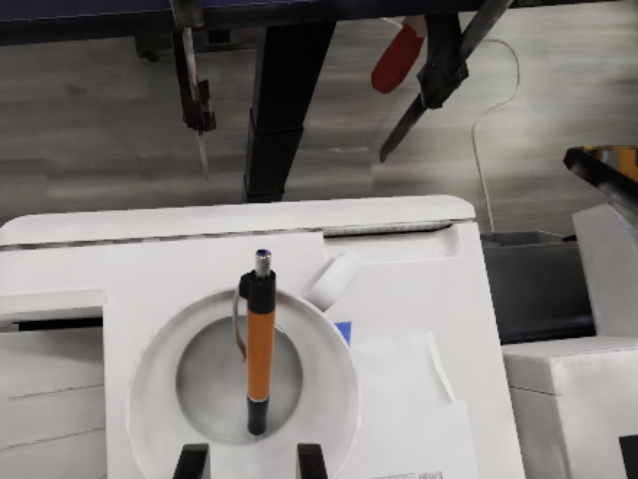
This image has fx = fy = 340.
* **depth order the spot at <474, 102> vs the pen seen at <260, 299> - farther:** the spot at <474, 102>
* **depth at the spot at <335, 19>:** 257 mm
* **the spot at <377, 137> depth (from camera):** 1511 mm
